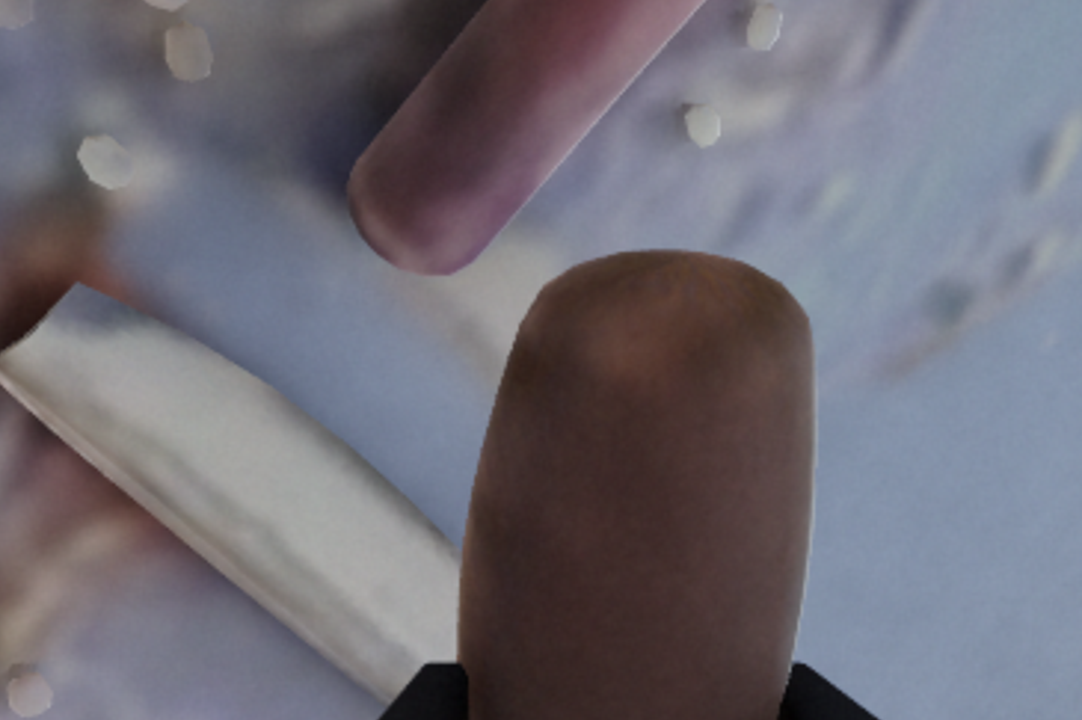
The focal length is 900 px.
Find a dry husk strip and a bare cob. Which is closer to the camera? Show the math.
Dry husk strip: pixel (102, 368), depth ≈ 14.7 cm
Bare cob: pixel (695, 442), depth ≈ 6.0 cm
Depths: 6.0 < 14.7
Answer: bare cob
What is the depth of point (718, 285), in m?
0.06
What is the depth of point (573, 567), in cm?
6.5
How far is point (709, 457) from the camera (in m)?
0.06
